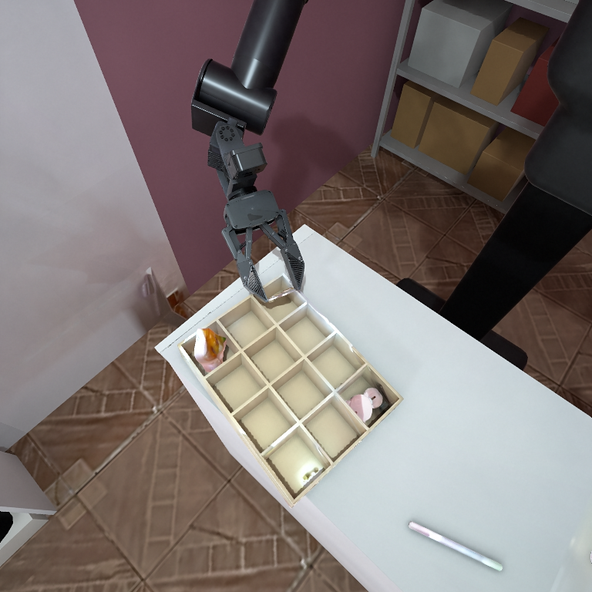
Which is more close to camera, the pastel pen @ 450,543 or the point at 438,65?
pastel pen @ 450,543
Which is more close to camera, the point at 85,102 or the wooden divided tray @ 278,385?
wooden divided tray @ 278,385
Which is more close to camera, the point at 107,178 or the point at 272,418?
point at 272,418
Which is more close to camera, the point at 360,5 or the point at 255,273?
point at 255,273
